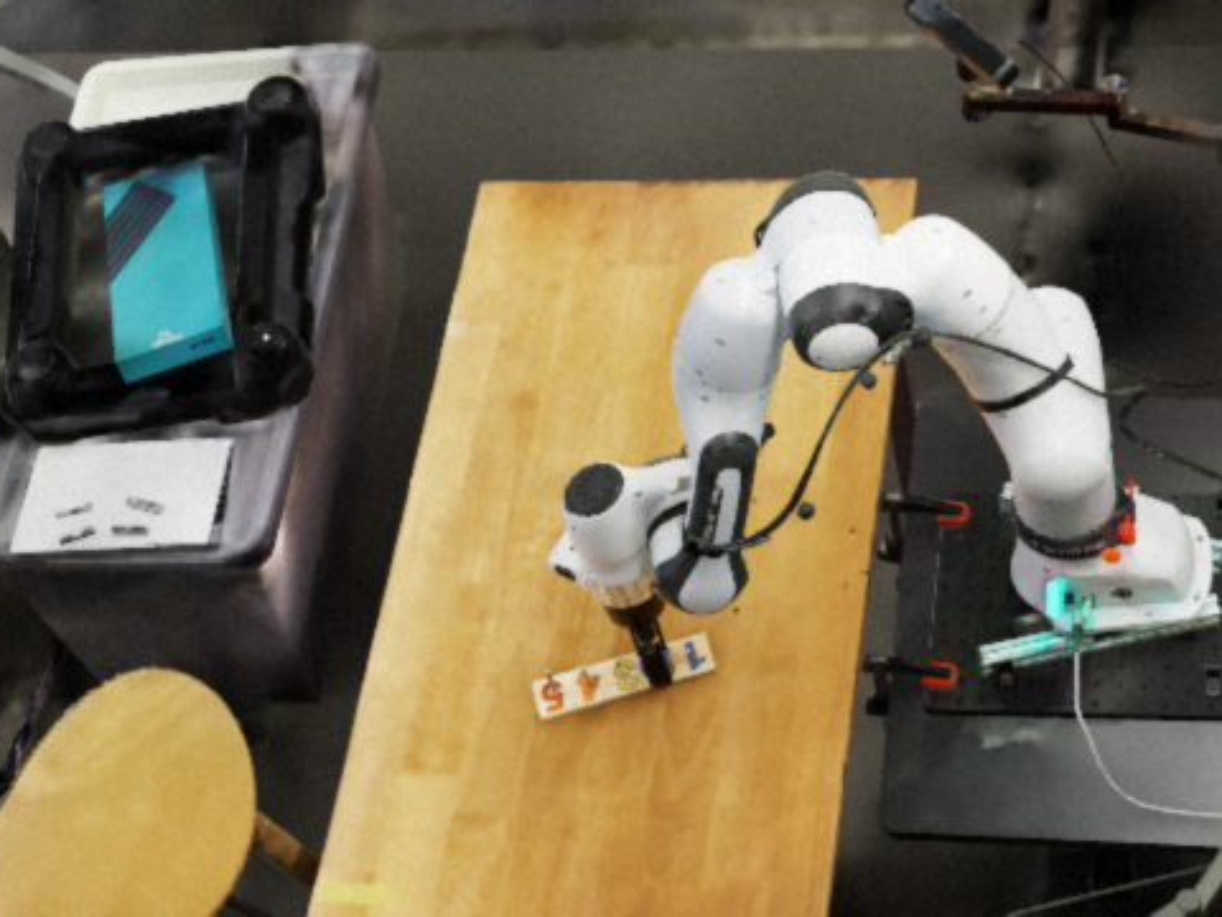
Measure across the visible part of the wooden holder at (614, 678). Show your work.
Real span: about 13.1 cm
Opposite edges: (535, 700), (641, 670)
Apparent span = sqrt((641 - 535)^2 + (700 - 670)^2) = 110 px
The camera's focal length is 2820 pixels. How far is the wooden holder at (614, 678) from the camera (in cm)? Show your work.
Distance = focal length * real span / apparent span = 2820 * 13.1 / 110 = 335.8 cm
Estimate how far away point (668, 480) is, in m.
3.059
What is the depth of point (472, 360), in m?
3.696
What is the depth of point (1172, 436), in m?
3.382
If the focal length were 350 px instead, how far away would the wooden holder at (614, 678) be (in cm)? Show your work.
Distance = focal length * real span / apparent span = 350 * 13.1 / 110 = 41.7 cm
